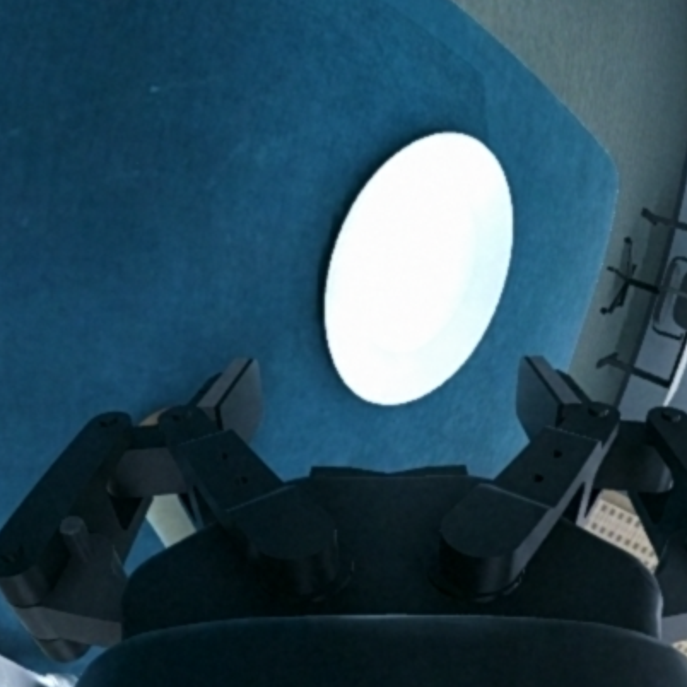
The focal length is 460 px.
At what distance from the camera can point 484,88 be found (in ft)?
0.98

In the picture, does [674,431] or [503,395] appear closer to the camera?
[674,431]

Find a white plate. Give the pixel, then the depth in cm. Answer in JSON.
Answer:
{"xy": [392, 245], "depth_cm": 30.1}

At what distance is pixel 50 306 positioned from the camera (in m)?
0.18

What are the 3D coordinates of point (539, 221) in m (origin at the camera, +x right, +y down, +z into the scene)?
(0.200, -0.124, 0.429)

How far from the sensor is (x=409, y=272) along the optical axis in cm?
32.3

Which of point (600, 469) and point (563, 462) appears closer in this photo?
point (563, 462)

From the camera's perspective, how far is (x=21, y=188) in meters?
0.15

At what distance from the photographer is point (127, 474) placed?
103 mm

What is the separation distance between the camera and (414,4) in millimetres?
228

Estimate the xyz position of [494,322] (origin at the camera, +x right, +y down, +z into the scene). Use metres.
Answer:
(0.150, -0.020, 0.440)

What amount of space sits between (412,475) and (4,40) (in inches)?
8.05

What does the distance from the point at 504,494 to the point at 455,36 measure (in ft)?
1.01

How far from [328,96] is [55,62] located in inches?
5.65

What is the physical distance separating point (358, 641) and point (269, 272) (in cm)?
23.3

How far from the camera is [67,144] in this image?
15.4cm

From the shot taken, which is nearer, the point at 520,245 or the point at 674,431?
the point at 674,431

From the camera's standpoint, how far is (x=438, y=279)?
349mm
